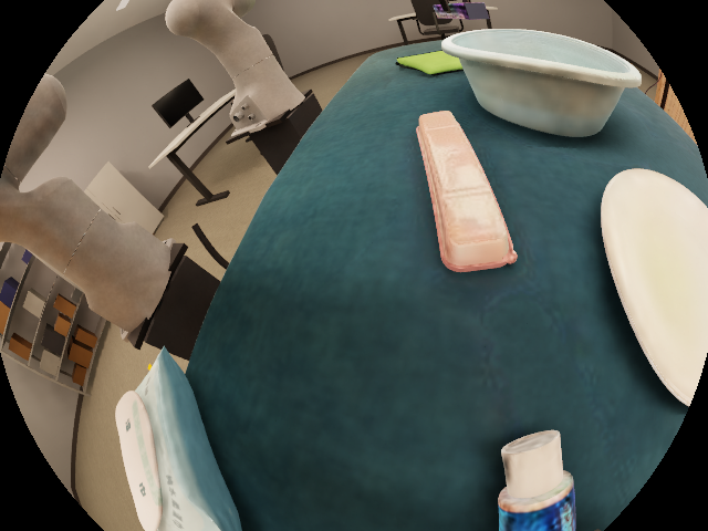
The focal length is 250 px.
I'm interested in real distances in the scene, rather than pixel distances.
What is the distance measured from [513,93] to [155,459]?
425mm

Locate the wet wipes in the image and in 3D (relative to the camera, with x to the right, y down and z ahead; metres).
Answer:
[151, 430], at (-0.141, 0.115, 0.106)

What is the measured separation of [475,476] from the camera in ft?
0.28

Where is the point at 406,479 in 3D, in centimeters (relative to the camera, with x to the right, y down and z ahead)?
(2.8, 11.5, 9.8)

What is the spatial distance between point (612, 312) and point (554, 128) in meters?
0.20

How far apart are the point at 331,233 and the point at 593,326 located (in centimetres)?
21.0

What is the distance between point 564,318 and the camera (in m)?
0.11

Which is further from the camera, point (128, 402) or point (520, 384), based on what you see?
point (128, 402)

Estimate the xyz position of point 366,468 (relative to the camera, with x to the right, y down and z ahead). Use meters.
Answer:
(0.007, 0.114, 0.108)

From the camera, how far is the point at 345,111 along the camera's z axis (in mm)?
367

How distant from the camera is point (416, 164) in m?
0.23

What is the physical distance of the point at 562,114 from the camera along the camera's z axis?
0.503 ft

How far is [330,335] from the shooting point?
0.535ft

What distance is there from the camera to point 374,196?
221mm

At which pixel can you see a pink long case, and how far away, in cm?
(457, 207), 15.4 cm

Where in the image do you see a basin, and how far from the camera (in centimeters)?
(566, 81), 11.9 centimeters

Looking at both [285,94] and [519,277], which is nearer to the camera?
[519,277]

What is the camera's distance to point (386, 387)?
5.19 inches

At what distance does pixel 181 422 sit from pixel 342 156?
31.0cm

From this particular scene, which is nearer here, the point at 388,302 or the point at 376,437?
the point at 376,437
